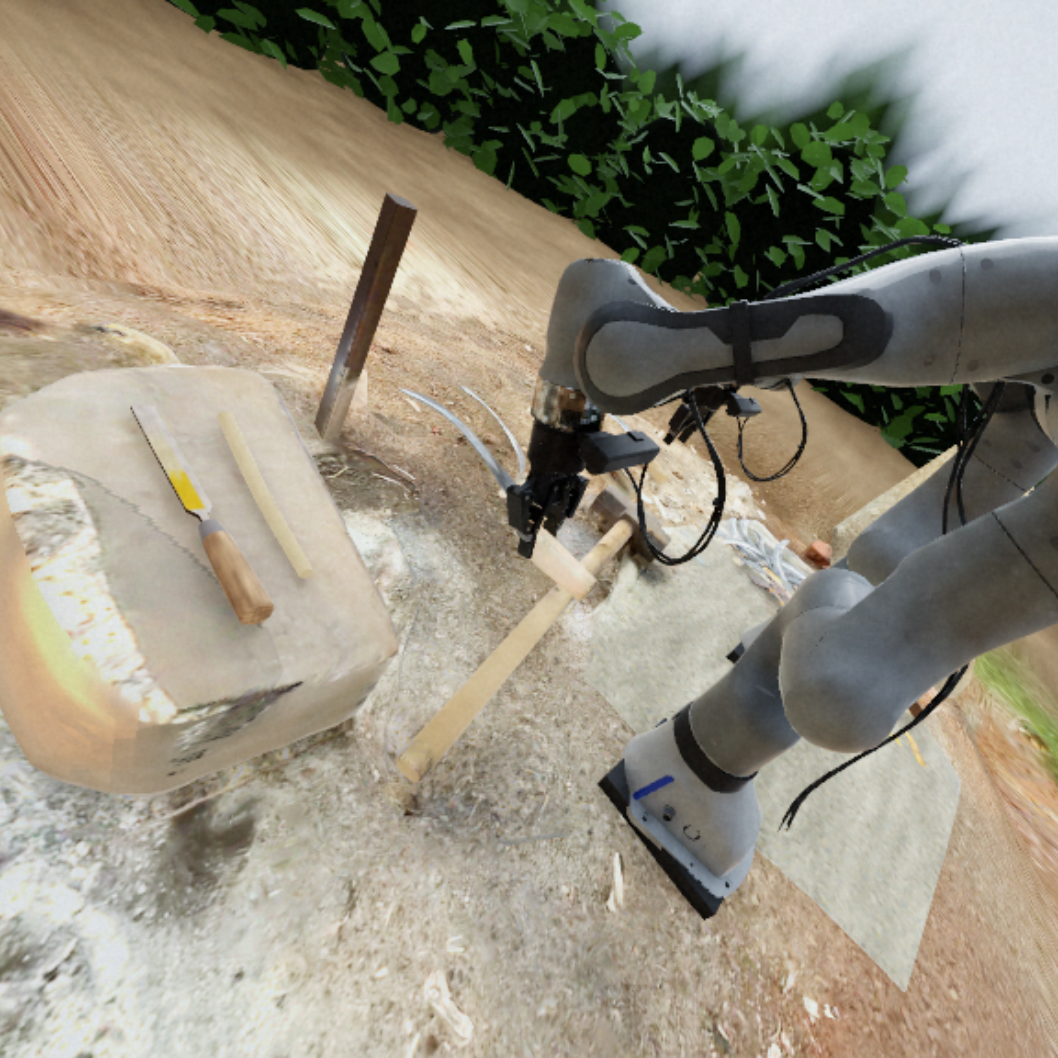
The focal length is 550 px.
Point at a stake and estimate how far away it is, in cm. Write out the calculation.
Location: (379, 285)
Edges: (323, 438), (403, 198)
Span in the image = √((403 - 323)² + (438 - 198)²) = 253 px
Actual span ≈ 40.8 cm
Distance from the camera = focal length × actual span / span in the image = 550 × 40.8 / 253 = 88.7 cm
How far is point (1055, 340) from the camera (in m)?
0.408
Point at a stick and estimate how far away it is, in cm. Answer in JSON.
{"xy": [300, 564], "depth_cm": 53.1}
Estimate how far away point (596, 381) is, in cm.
49.0
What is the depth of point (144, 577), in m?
0.467
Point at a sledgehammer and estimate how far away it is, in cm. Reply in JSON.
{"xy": [417, 755], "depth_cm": 63.6}
